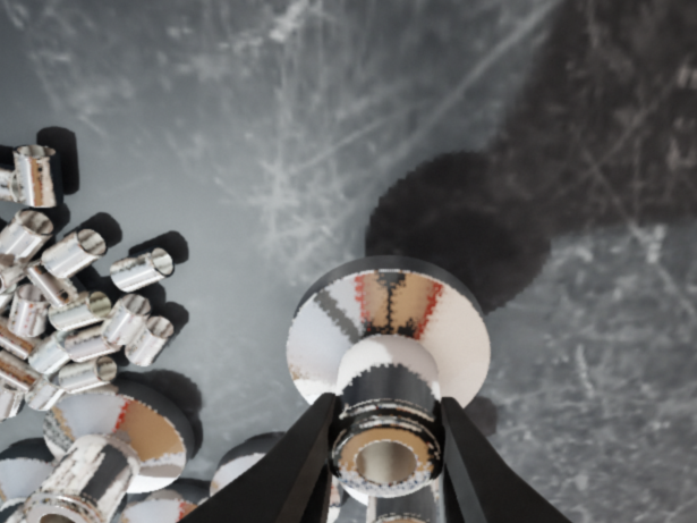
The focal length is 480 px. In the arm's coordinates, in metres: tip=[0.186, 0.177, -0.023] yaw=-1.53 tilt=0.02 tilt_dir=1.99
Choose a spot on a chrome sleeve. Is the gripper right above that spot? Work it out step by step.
Chrome sleeve: pixel (59, 289)
Going straight down, the gripper lands at: (395, 293)
Error right in the picture ~ -0.110 m
Error up in the picture ~ 0.001 m
Picture right, in the arm's axes = (cos(yaw), sin(yaw)) = (cos(-1.53), sin(-1.53)) = (0.041, -0.999)
Picture up, in the arm's axes = (-sin(yaw), cos(yaw)) = (0.999, 0.041)
Move = error right * picture right + error up * picture up = -0.110 * (0.041, -0.999) + 0.001 * (0.999, 0.041) = (-0.004, 0.110) m
Goal = tip + move = (0.186, 0.177) + (-0.004, 0.110) = (0.182, 0.287) m
Distance to move = sqrt((-0.004)**2 + 0.110**2) = 0.110 m
Lined up (within 0.02 m)? 0.110 >= 0.02, so no
